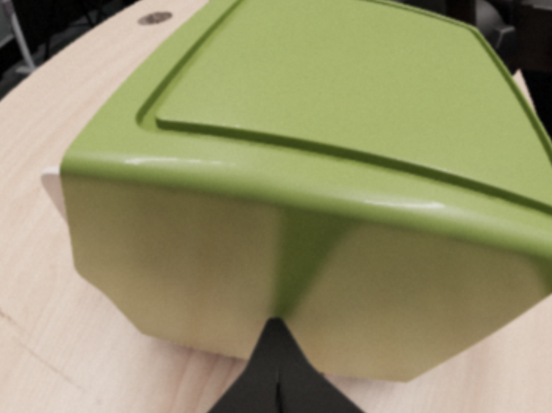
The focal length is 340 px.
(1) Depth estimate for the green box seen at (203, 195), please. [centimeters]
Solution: The camera is 6.2 cm from the green box seen at (203, 195).
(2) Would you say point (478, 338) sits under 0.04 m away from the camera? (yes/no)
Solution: no
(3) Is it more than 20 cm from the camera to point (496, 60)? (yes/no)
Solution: no
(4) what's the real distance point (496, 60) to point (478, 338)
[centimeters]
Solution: Estimated: 10.9 cm.
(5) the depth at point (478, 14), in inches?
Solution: It's 7.1 in away.
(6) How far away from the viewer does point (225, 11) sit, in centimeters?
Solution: Close to 11.3 cm.
